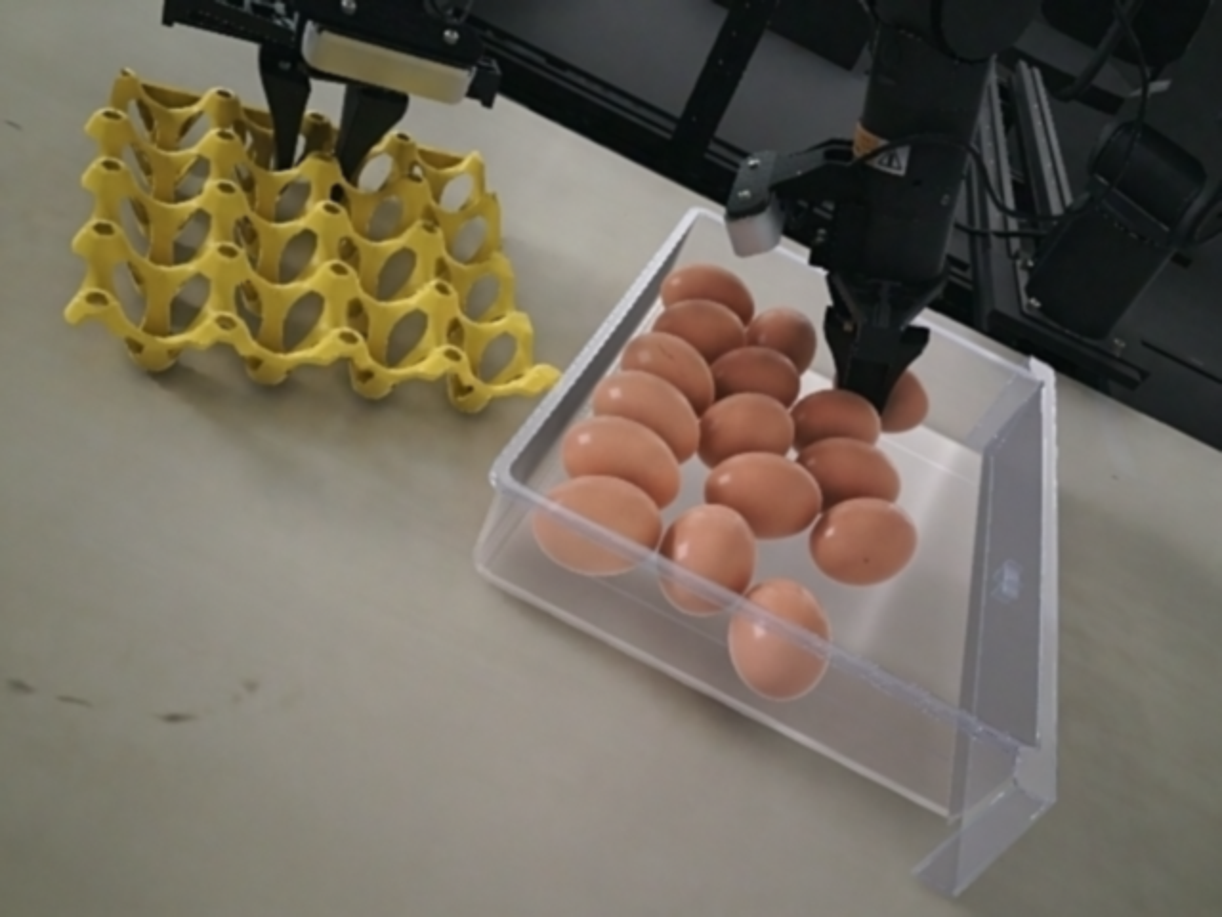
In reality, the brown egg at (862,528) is 5.3 cm wide.
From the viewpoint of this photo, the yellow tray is 51.2 cm away.
